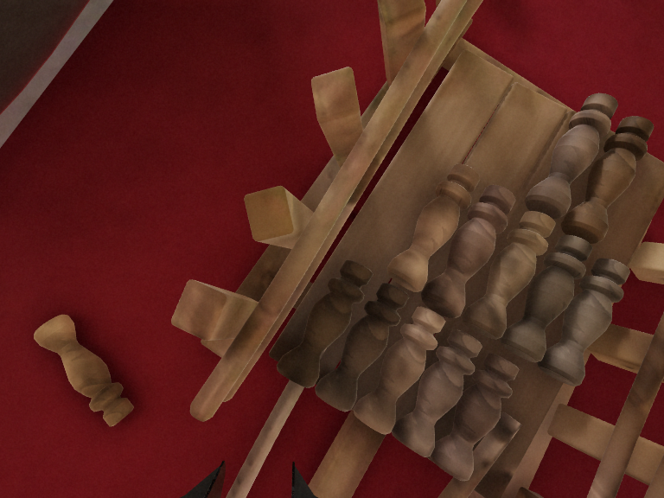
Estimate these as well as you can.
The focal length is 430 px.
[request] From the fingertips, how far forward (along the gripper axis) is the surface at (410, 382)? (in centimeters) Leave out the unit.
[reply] 7.5
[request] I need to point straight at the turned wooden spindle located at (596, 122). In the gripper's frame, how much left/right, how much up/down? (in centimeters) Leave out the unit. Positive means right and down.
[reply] (18.1, -14.1)
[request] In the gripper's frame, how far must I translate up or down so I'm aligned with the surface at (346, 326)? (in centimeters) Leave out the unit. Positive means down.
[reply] -3.0
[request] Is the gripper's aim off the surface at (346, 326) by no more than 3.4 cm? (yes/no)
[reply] no
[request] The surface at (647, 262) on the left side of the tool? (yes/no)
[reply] no
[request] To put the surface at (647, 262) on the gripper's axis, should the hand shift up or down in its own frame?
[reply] up
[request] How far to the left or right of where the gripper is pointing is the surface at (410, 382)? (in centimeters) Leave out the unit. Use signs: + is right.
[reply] 7.2
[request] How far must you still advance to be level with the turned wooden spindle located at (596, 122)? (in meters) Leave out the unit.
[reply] 0.101
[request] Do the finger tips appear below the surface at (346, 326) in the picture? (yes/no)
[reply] yes
